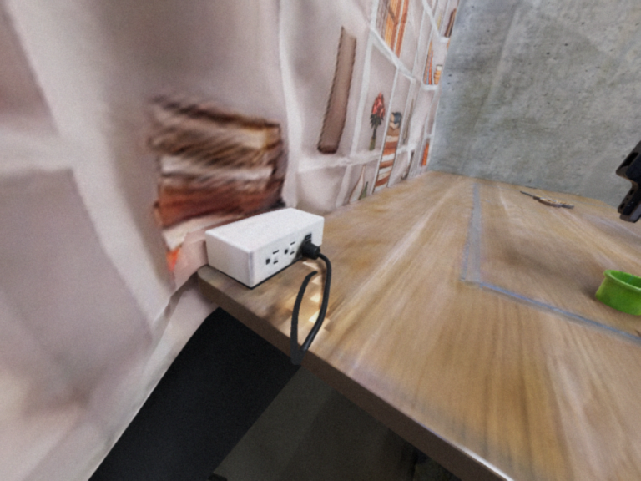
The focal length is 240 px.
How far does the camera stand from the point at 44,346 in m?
0.121

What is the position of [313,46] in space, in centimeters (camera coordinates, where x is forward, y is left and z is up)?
(28.3, 0.9, 23.4)

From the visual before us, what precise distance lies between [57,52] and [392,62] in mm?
559

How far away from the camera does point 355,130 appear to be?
0.451 m

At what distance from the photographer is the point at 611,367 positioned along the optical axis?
8.04 inches

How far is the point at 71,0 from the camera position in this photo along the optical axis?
0.134m

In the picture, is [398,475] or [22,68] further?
[398,475]

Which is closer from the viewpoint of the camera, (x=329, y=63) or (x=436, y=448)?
(x=436, y=448)

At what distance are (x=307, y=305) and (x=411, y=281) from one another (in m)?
0.140

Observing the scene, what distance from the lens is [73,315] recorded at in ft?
0.448

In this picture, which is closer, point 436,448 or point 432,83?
point 436,448

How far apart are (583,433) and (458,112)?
1.485 metres

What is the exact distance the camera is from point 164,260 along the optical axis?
8.63 inches

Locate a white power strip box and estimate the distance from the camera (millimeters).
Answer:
(274, 240), 251 millimeters

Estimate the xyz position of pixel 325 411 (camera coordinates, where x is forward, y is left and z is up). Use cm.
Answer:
(95.6, -2.2, -69.4)

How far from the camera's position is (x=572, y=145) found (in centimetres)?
107.3

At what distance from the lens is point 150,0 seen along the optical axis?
153 mm

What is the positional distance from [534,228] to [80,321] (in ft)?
2.544

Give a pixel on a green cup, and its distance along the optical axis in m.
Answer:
(623, 300), 0.279 m
